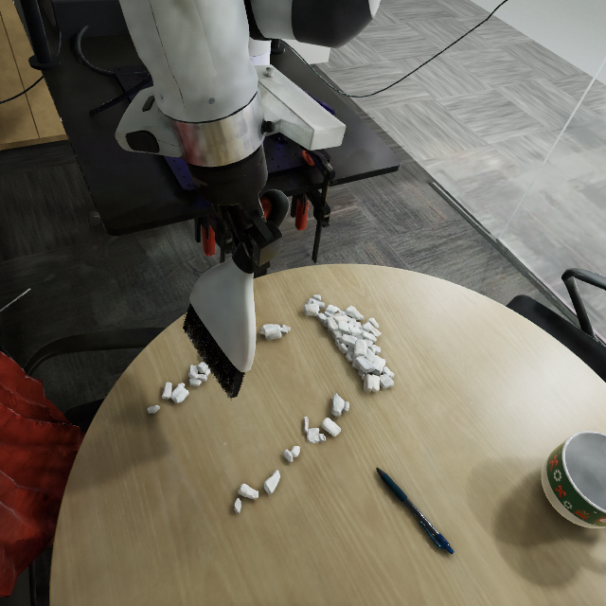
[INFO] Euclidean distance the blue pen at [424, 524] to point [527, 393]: 31 centimetres
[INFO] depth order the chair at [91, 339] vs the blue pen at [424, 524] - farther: The chair
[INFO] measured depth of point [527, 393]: 84 centimetres
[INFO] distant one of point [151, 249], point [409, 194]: Point [409, 194]
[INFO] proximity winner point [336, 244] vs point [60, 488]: Point [60, 488]
